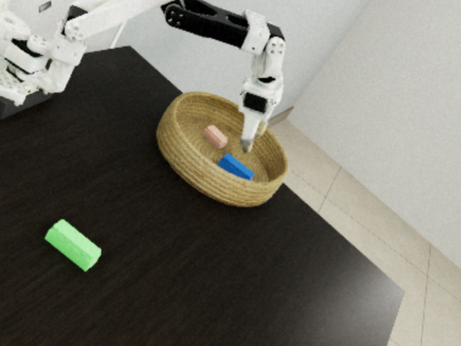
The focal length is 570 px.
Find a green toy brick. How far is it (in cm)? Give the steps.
Location: (78, 246)
Endpoints: (52, 227), (94, 261)
Size in the image = √((94 − 52)² + (261 − 227)²) = 54 px
Real size ≈ 5.6 cm
Depth = focal length × real size ÷ size in the image = 570 × 5.6 ÷ 54 = 59.1 cm
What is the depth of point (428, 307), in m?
2.476
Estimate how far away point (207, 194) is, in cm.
81.7
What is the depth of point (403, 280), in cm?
252.0
